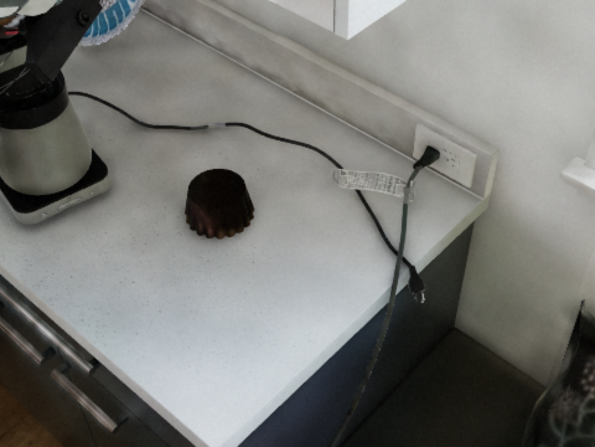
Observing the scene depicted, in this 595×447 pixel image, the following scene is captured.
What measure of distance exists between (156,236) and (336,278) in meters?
0.310

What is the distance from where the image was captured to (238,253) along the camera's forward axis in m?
1.370

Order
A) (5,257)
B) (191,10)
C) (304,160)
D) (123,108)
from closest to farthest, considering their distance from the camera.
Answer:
(5,257), (304,160), (123,108), (191,10)

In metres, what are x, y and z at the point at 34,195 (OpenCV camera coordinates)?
(-0.440, -0.047, 1.418)

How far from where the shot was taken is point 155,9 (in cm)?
183.2

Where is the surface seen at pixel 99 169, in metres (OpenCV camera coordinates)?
(-0.340, -0.093, 1.455)

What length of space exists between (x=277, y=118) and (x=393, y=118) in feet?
0.782

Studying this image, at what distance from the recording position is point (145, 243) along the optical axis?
139.0 centimetres

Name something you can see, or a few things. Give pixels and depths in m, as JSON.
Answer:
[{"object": "coffee pot", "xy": [36, 163], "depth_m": 1.361}, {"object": "dark brown fluted cylinder", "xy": [220, 203], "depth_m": 1.367}]

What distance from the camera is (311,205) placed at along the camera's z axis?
4.731ft

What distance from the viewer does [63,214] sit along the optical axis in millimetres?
1441

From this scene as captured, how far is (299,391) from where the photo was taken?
4.245 feet

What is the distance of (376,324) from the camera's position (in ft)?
4.605

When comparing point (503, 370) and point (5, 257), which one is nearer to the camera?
point (5, 257)

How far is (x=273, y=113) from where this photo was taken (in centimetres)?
161.3

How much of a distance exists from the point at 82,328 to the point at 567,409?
0.787 metres

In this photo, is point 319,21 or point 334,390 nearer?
point 319,21

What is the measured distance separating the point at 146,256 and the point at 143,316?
0.121 meters
